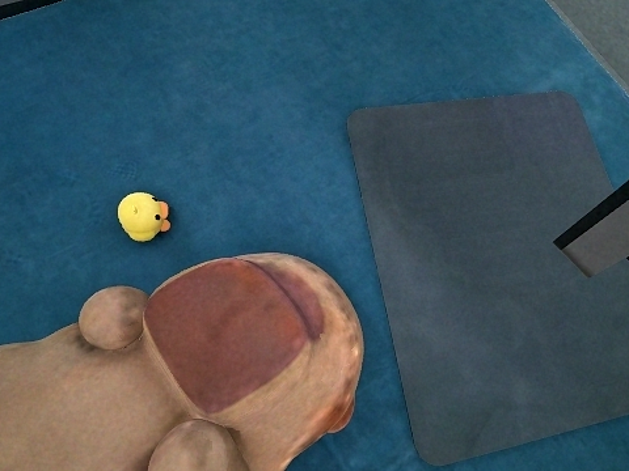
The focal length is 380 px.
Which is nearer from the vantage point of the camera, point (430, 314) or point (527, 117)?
point (430, 314)

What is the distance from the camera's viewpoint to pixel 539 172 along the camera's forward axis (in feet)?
1.09

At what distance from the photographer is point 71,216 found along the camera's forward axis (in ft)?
0.98

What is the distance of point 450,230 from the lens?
0.31m

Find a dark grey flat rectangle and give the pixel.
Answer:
(425,172)

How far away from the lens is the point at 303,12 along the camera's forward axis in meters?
0.37

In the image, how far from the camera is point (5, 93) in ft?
1.06

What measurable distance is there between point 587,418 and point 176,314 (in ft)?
1.01

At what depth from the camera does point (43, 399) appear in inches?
6.26

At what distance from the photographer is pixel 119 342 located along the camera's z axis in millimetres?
171

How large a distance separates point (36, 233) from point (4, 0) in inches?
8.62

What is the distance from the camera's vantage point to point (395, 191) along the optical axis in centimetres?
31.8

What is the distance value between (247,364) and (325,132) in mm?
232

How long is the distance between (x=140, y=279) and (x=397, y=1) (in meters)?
0.36

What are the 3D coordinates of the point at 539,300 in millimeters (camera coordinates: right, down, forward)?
(186, 54, 298)

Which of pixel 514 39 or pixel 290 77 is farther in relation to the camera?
pixel 514 39

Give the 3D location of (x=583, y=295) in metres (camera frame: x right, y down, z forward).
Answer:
(0.229, 0.051, 0.302)

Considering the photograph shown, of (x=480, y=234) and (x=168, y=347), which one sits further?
(x=480, y=234)
